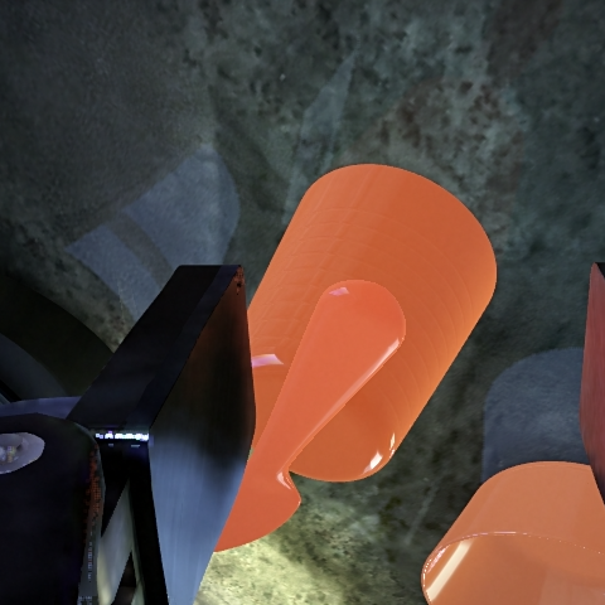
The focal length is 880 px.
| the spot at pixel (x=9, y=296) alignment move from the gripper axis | left 7.3 inches and down 4.4 inches |
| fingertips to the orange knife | 4.4 inches |
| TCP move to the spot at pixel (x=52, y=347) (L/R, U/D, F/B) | left 6.6 inches, down 5.3 inches and forward 10.5 inches |
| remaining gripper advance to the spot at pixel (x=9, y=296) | 10.9 inches |
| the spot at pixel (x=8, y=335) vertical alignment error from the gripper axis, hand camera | down 4.9 inches |
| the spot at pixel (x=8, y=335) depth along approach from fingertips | 10.2 inches |
